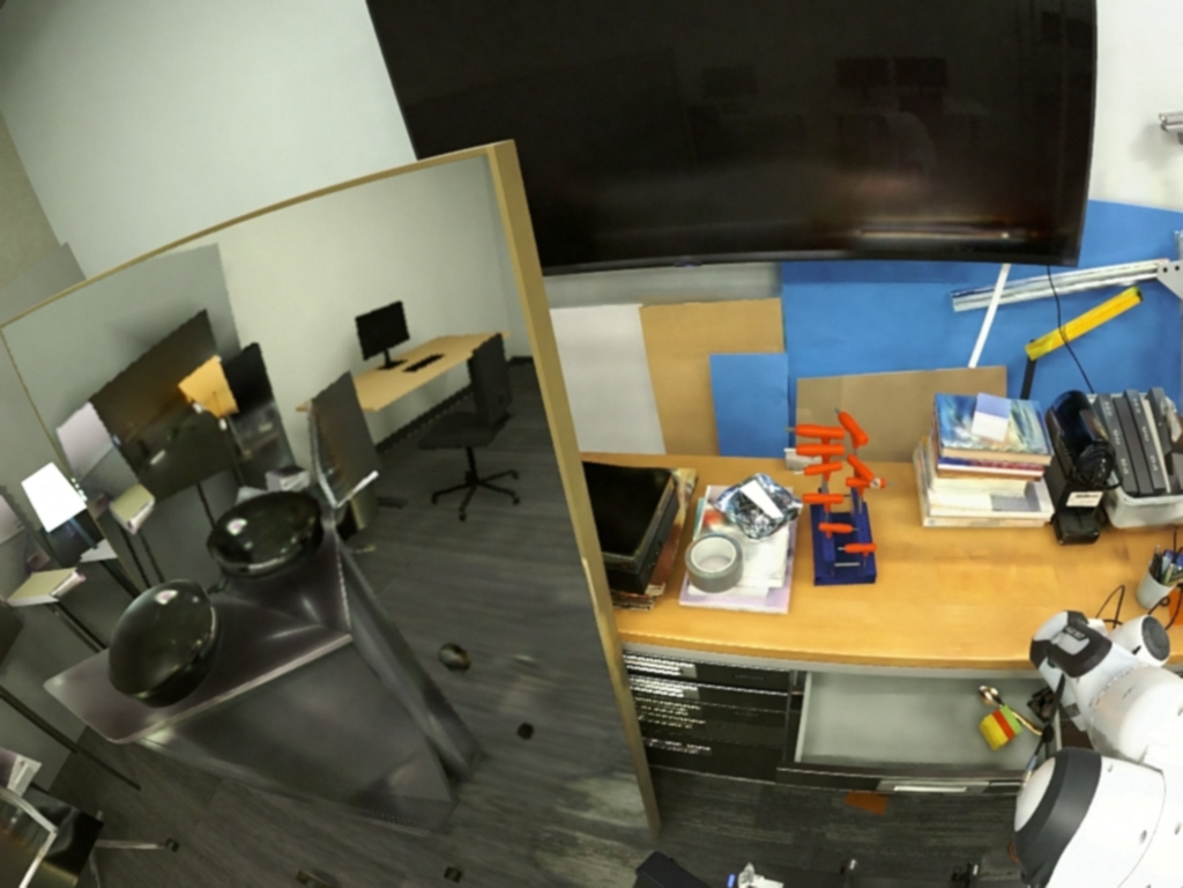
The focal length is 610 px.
(1) From this vantage point, how far off is the silver foil bag seen at (779, 509)?
Solution: 1.139 m.
(2) Quick check: width of the silver foil bag seen at (779, 509)?
Solution: 0.124 m.
(3) camera to the book seen at (1025, 431) distance pls
Solution: 1.020 m.
(4) From the camera, how far is the drawer seen at (778, 701)?
Solution: 1.135 m.
